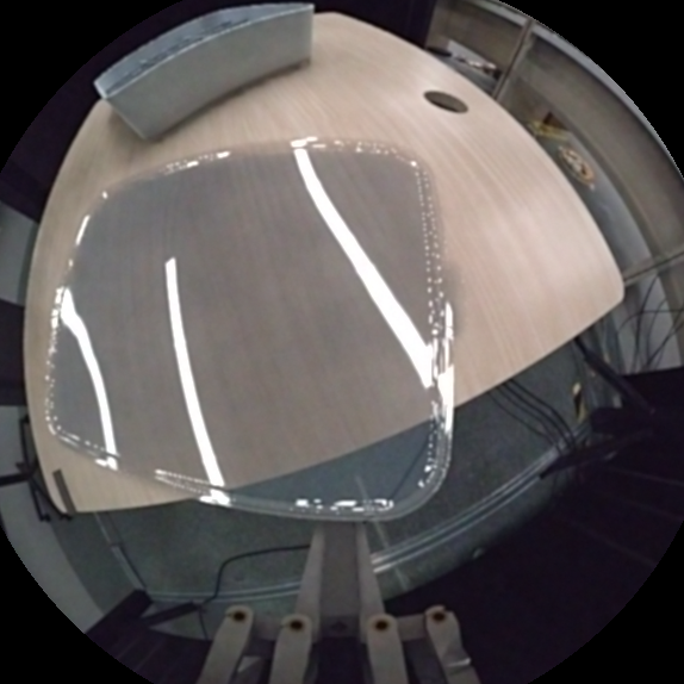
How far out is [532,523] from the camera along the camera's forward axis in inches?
24.90

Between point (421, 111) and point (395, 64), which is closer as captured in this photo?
point (421, 111)

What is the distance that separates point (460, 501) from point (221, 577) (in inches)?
34.49

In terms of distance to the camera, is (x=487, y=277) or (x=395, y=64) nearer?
(x=487, y=277)

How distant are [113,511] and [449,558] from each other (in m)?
1.302

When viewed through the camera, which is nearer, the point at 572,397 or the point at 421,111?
the point at 421,111

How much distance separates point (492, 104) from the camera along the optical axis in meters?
0.180

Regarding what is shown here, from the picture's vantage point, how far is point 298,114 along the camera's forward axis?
0.546 feet

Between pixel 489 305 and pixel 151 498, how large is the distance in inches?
9.53

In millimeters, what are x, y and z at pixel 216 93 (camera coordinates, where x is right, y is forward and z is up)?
(-126, 160, 252)

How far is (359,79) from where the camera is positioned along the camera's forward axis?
0.591 ft

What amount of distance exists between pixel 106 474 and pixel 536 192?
0.402 m

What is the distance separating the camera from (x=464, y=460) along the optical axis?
2.243ft

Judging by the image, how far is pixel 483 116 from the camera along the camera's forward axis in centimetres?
17.3

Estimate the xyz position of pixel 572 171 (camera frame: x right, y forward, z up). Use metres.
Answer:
(1.363, 0.898, 1.027)

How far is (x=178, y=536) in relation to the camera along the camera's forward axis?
2.056ft

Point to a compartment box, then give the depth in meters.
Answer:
(190, 97), 0.144 meters

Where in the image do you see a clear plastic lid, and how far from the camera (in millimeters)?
(206, 355), 126 millimeters

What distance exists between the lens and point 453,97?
0.180 metres
